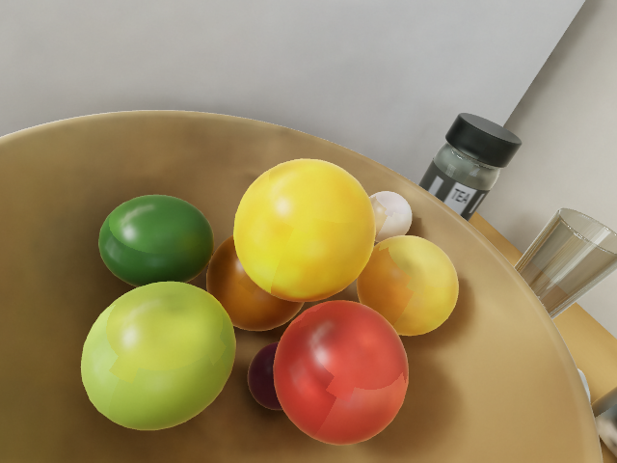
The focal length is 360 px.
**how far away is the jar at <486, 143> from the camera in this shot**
approximately 31.3 centimeters

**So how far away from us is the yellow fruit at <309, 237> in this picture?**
approximately 16.4 centimeters

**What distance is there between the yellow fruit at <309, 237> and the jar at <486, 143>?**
approximately 23.2 centimeters

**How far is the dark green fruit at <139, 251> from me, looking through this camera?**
approximately 19.1 centimeters

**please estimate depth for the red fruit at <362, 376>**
approximately 15.0 centimeters

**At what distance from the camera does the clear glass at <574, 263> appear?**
approximately 32.4 centimeters

